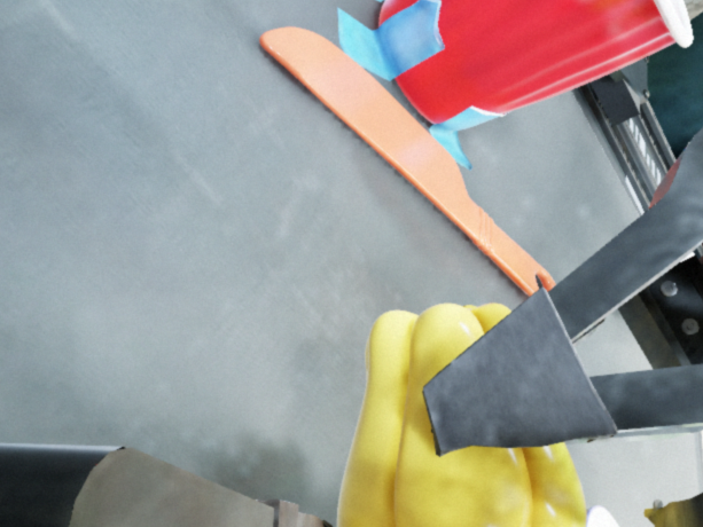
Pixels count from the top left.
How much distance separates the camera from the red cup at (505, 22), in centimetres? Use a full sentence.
The red cup at (505, 22) has a depth from the camera of 24.5 centimeters.

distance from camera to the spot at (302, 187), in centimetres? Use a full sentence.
The distance between the lens and the spot at (302, 187) is 21.2 centimeters.

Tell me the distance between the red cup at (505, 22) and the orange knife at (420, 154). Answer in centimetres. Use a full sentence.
From the red cup at (505, 22) to the orange knife at (420, 154) it is 6.2 centimeters.

